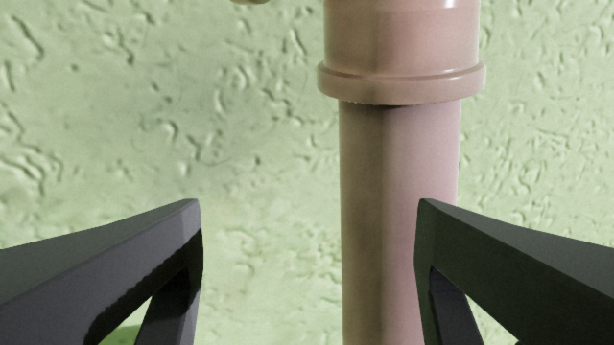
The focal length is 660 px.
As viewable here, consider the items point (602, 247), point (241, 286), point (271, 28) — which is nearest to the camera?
point (602, 247)

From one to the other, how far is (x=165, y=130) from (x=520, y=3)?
21.9 cm

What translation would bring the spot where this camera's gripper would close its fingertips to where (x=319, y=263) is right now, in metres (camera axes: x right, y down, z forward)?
(0.008, 0.046, 0.285)

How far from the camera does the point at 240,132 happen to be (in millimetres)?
350

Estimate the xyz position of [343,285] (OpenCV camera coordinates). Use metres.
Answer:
(0.009, 0.026, 0.152)

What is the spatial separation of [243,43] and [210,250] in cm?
12.0

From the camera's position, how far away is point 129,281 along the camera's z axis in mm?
79

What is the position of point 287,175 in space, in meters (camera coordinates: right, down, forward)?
(-0.011, 0.002, 0.373)

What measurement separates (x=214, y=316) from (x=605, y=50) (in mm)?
303

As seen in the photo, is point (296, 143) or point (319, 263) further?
point (319, 263)

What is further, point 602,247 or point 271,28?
point 271,28

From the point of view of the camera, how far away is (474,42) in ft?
0.420

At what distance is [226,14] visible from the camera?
321 millimetres

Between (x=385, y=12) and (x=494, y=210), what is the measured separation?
354 millimetres

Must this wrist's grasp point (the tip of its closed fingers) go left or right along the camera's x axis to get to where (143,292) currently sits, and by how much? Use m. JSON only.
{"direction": "left", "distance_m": 0.021}

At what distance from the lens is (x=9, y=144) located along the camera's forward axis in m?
0.306

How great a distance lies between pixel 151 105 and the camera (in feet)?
1.065

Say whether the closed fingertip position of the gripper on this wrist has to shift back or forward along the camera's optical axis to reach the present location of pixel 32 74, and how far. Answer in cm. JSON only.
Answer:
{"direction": "forward", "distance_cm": 17.2}

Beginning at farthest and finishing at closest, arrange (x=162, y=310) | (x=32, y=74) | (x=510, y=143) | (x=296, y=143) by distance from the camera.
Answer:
(x=510, y=143) → (x=296, y=143) → (x=32, y=74) → (x=162, y=310)

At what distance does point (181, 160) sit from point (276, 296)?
114 mm

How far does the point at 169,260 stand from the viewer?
0.318 ft

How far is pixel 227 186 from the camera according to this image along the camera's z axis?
36.1 centimetres

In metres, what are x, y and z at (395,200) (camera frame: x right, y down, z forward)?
(0.018, 0.006, 0.135)

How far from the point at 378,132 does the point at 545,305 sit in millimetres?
71

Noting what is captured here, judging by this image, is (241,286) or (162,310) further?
(241,286)

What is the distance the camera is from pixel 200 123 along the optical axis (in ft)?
1.111

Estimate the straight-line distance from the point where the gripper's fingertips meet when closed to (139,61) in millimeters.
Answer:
215
